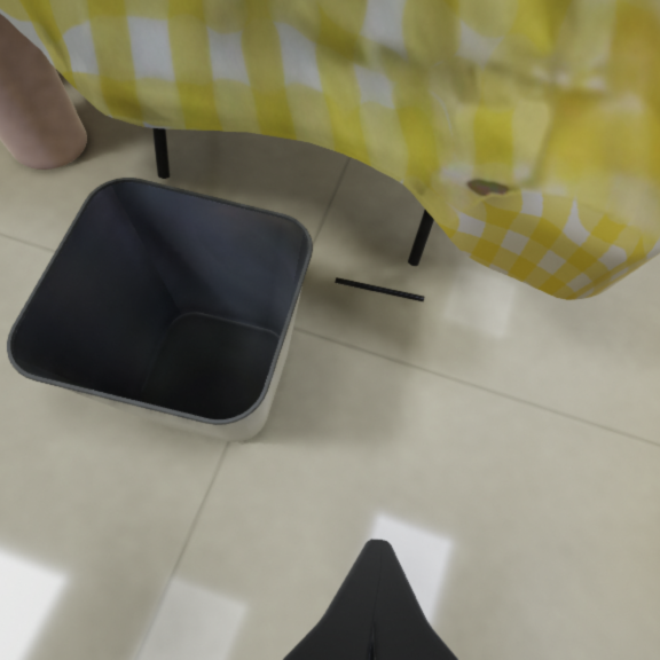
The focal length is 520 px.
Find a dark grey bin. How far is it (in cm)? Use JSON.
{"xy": [110, 308], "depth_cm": 59.9}
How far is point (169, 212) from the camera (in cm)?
57.7
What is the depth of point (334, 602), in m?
0.078
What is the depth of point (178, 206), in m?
0.565
